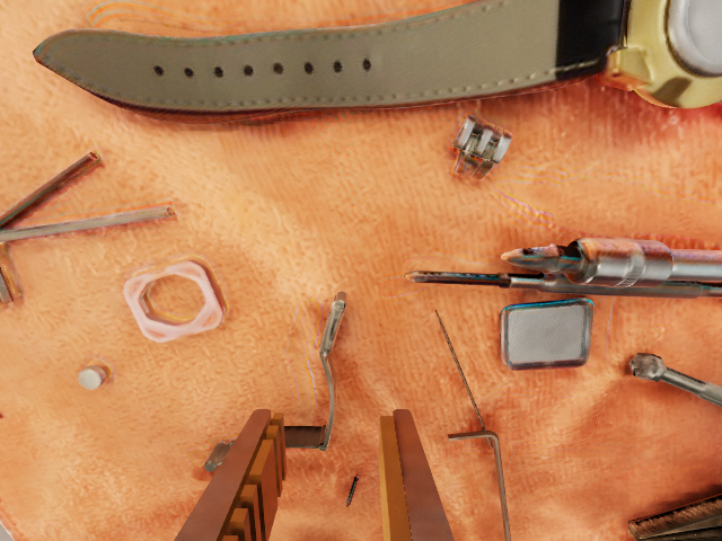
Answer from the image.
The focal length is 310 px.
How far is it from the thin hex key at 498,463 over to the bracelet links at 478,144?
91 mm

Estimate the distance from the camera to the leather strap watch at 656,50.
55 mm

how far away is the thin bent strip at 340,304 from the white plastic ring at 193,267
39 mm

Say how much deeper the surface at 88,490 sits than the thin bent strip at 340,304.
23 mm

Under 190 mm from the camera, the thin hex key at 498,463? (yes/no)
yes

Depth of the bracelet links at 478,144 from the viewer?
73 mm

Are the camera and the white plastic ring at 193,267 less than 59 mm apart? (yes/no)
no

